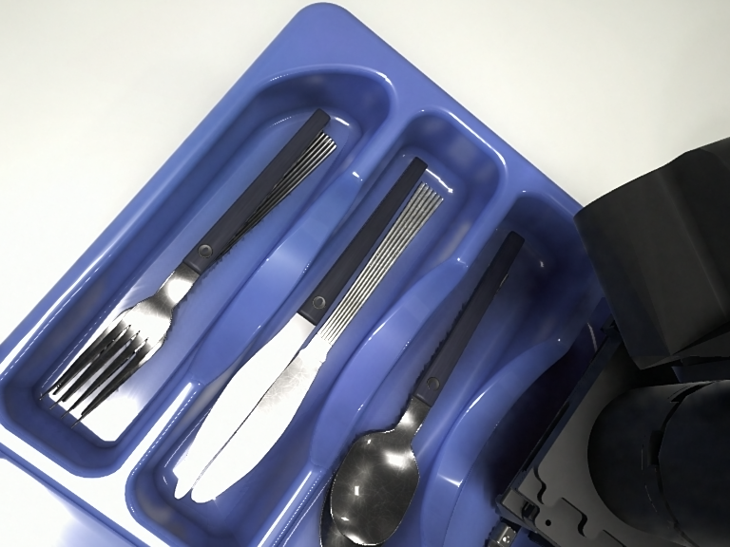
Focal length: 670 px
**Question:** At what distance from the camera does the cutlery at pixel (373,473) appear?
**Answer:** 0.345 metres.

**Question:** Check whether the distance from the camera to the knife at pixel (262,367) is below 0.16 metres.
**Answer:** No.

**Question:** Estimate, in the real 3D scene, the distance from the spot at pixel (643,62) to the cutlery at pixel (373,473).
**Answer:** 0.316 metres.

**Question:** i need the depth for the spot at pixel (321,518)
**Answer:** 0.328 metres.

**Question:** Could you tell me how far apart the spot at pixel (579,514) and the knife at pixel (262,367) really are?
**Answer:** 0.165 metres.

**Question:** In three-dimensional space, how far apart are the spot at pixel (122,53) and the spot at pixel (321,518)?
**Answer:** 0.262 metres.

